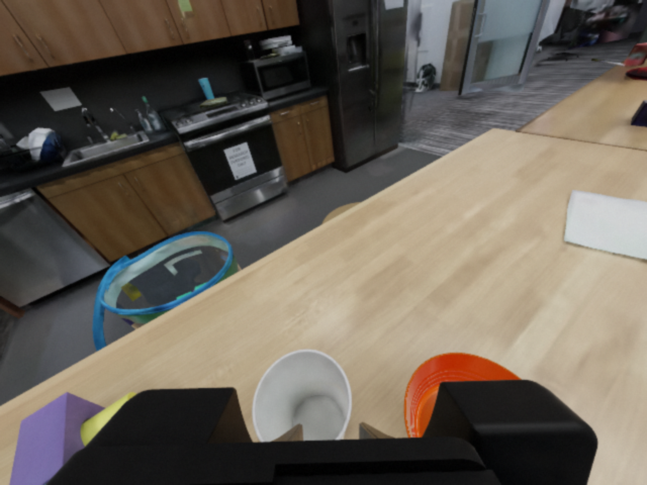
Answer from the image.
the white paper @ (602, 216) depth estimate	41.4 cm
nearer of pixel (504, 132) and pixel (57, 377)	Pixel (57, 377)
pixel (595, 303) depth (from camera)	31.0 cm
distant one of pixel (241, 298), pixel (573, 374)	Pixel (241, 298)
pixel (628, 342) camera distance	27.3 cm
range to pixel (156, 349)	35.1 cm
